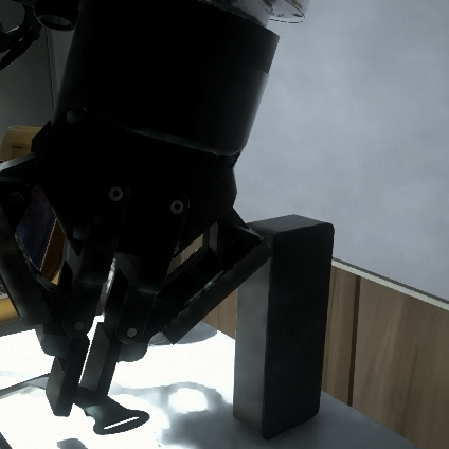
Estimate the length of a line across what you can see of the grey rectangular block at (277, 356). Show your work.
True size ≈ 13.3 cm
Endpoints: (271, 439), (289, 214)
Apparent size = √((289 - 271)² + (439 - 214)²) = 226 px
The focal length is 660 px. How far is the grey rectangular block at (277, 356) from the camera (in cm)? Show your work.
Depth = focal length × true size / apparent size = 660 × 13.3 / 226 = 38.8 cm
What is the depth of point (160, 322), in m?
0.28
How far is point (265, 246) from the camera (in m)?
0.29
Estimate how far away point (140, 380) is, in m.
0.46
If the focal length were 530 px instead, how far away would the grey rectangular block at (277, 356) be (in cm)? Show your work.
Depth = focal length × true size / apparent size = 530 × 13.3 / 226 = 31.2 cm
